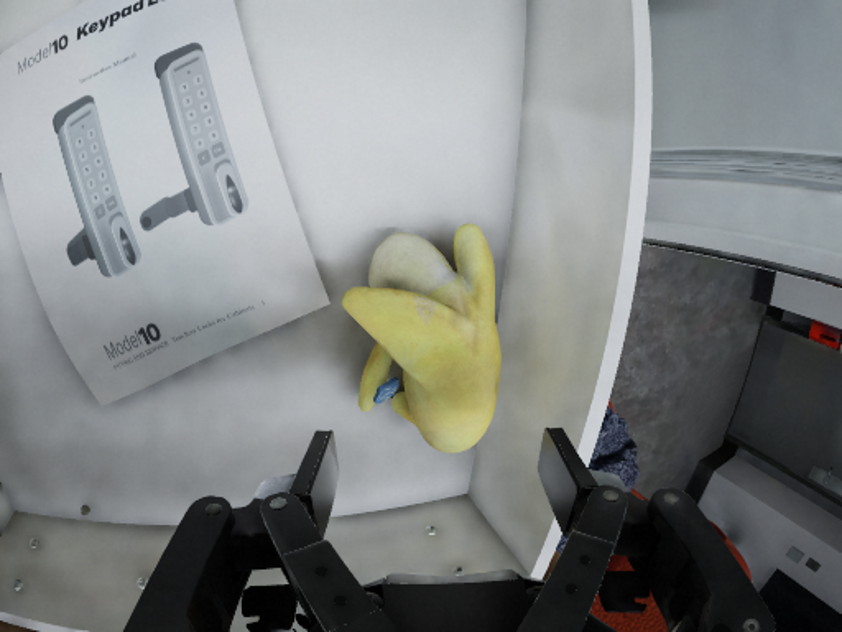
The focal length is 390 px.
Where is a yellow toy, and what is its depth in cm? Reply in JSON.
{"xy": [441, 321], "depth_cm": 16.8}
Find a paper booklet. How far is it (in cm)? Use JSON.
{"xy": [134, 114], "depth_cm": 13.7}
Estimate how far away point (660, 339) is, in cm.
150.5
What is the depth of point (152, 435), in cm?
18.5
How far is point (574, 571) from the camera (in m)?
0.066
